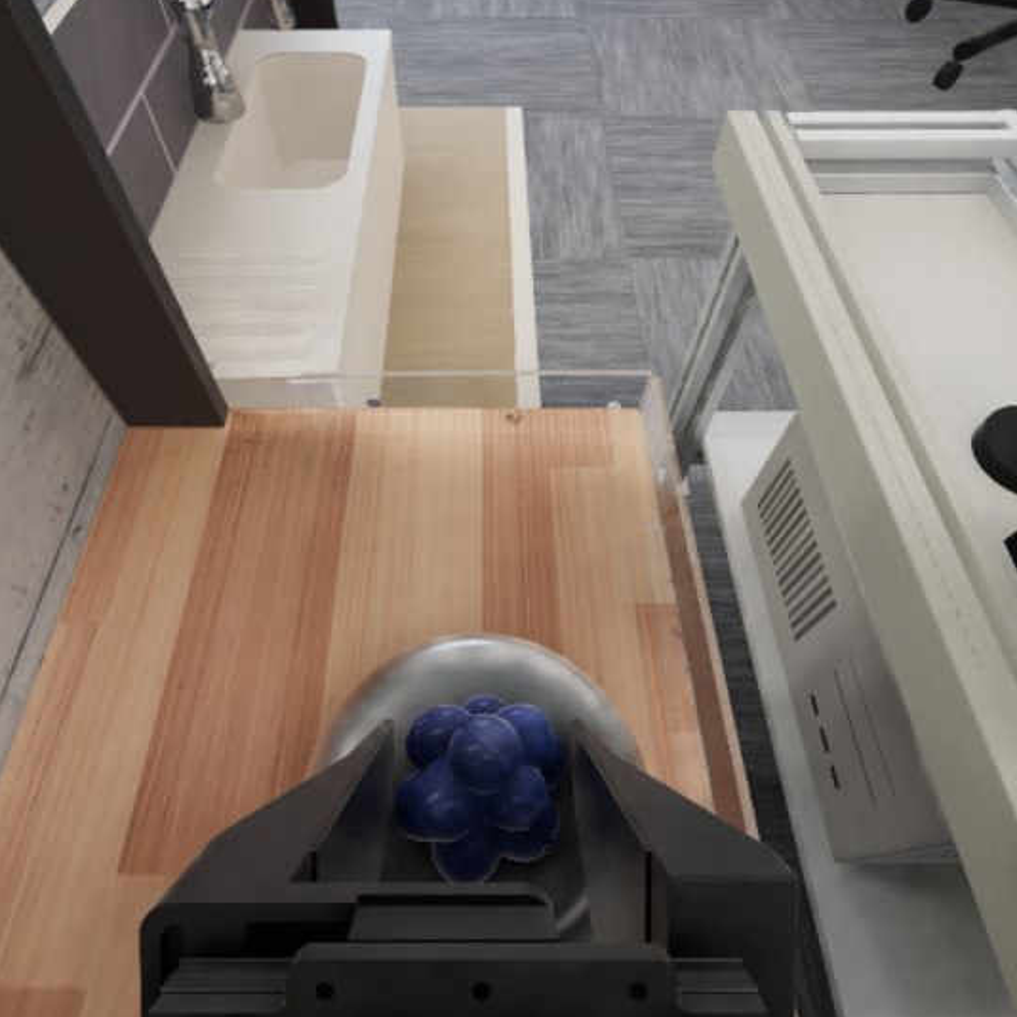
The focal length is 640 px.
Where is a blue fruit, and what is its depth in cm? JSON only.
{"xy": [496, 774], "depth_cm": 14.5}
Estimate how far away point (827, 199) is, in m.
0.484
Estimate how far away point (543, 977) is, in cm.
8.2
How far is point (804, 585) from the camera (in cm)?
55.0
